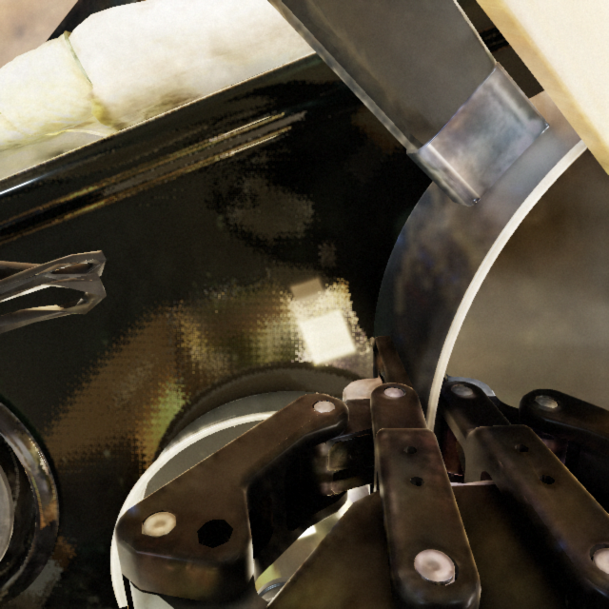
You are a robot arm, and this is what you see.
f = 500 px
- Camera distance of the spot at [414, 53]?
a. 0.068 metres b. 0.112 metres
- b
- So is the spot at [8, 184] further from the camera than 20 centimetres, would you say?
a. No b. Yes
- b
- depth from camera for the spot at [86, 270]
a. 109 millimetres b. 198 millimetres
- a
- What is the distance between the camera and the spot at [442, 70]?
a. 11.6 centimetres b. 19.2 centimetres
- a
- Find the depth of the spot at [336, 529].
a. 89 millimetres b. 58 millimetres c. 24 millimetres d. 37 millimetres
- a
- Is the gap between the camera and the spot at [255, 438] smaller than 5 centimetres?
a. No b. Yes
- a
